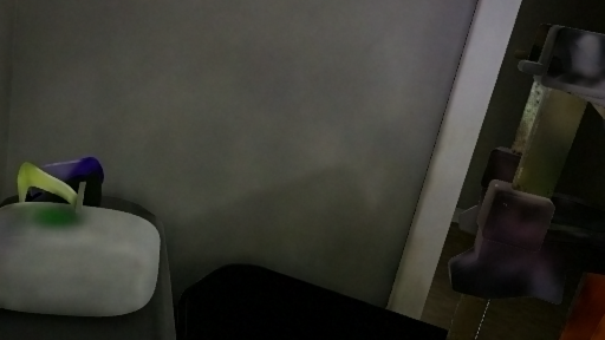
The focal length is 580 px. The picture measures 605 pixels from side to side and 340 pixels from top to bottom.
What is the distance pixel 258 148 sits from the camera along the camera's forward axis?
840 mm

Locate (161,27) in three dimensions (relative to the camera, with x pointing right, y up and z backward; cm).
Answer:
(-18.7, 18.9, -77.0)

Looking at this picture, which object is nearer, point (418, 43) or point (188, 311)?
point (188, 311)

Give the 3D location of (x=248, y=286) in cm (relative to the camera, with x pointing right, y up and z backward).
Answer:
(-8.1, -17.5, -87.1)

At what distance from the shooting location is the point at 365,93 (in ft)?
2.737

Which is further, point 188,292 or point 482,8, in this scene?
point 482,8

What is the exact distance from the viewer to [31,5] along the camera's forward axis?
29.17 inches

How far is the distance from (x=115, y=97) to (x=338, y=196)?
13.83 inches

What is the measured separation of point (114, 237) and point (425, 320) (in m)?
1.599

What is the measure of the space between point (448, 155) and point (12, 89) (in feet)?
2.036

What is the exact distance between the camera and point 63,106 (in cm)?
78.6

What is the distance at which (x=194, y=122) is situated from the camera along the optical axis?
0.816 m

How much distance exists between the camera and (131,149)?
81.7cm

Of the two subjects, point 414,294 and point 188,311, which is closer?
point 188,311

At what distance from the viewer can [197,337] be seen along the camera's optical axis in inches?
32.09

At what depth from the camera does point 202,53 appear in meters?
0.787

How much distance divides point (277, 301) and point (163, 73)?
0.369 meters

